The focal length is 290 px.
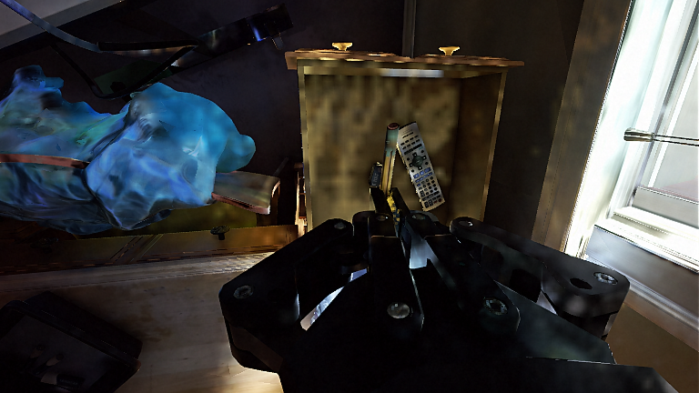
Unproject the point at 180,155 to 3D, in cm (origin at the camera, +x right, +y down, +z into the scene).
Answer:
(-18.2, -4.5, 31.0)

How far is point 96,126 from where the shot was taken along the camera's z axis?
34.8 cm

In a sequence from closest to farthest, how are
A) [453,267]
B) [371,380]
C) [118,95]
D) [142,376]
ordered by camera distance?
[371,380]
[453,267]
[142,376]
[118,95]

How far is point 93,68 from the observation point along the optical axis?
95.6cm

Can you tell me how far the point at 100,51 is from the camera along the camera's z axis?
332 millimetres

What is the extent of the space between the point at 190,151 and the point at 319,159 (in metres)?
0.278

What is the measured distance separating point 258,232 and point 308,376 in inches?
19.59

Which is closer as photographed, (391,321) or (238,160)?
(391,321)

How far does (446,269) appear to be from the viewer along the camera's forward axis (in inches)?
3.50

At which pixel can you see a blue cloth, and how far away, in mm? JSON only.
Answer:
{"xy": [144, 183], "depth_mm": 306}

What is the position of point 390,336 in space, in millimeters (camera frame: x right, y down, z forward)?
(10, 34, 69)

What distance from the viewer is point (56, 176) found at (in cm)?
29.7

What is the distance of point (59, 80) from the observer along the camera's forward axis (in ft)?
1.250

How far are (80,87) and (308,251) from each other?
1298mm

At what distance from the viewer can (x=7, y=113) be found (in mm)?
313

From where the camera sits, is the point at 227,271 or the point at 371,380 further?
the point at 227,271

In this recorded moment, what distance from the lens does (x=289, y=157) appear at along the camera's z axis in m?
1.155

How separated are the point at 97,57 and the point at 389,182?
124.4 centimetres
